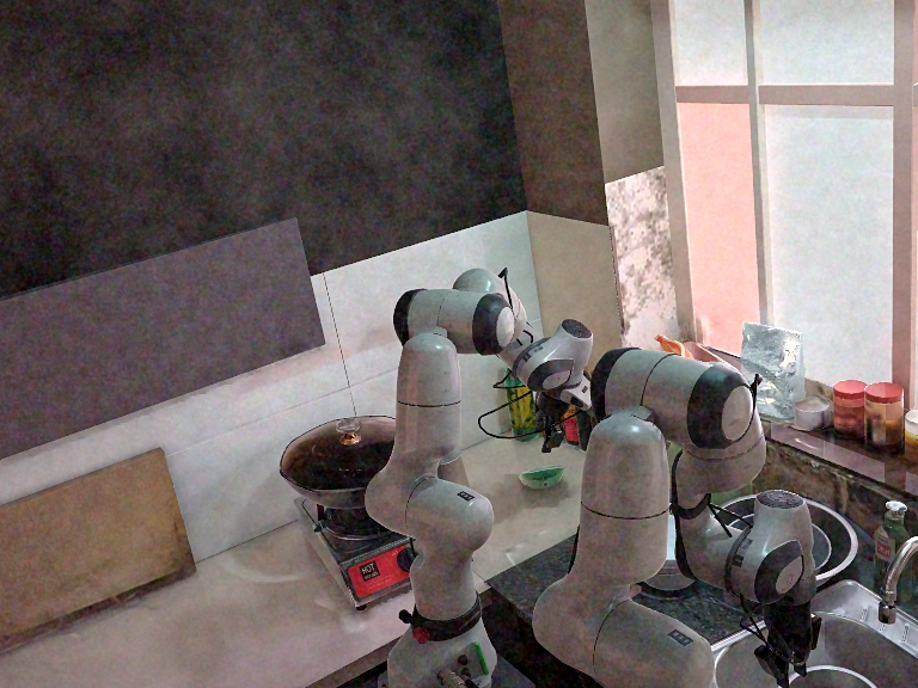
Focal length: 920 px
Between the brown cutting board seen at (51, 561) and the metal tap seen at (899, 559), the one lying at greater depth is the brown cutting board.
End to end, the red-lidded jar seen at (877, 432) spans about 0.14 metres.
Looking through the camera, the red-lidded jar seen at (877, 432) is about 1.83 metres away.
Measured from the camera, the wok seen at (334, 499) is 1.97 metres away.
